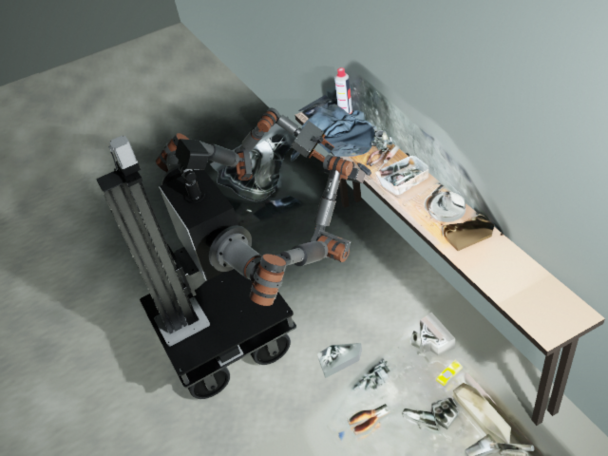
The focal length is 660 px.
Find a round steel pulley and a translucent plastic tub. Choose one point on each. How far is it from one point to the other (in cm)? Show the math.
Round steel pulley: at (446, 205), depth ≈ 265.3 cm
Translucent plastic tub: at (382, 179), depth ≈ 280.6 cm
Difference in the image plane ≈ 26.7 cm
Depth difference = 280.6 − 265.3 = 15.3 cm
Total distance = √(difference in the image plane² + depth difference²) = √(26.7² + 15.3²) = 30.8 cm
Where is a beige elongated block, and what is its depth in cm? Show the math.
Position in the image: (484, 421)
Edge pixels: (475, 421), (492, 406)
Size in pixels = √((492 − 475)² + (421 − 406)²) = 23 px
Real size ≈ 9.2 cm
Depth = focal length × real size ÷ size in pixels = 660 × 9.2 ÷ 23 = 264.0 cm
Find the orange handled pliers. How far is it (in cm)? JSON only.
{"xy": [370, 415], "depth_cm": 272.0}
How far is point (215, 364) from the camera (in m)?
2.677
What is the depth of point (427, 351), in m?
2.910
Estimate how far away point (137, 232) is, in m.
2.296
